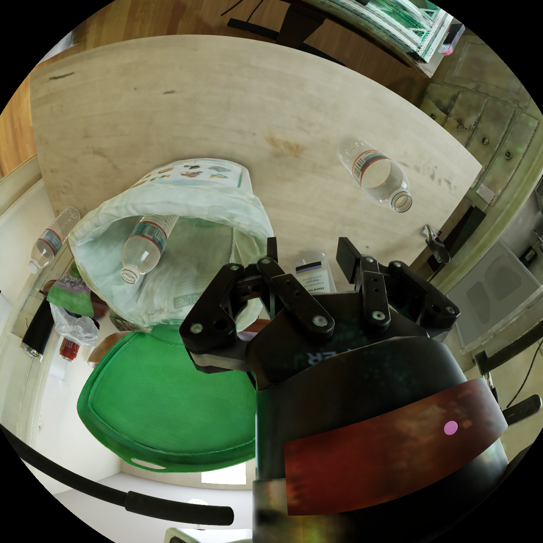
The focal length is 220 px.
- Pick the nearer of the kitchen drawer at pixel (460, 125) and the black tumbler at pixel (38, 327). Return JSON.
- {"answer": "black tumbler"}
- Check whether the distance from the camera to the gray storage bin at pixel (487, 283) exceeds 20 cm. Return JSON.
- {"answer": true}
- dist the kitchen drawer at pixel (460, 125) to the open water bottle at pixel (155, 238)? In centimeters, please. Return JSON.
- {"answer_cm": 122.5}
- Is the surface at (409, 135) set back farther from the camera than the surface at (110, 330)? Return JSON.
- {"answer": false}
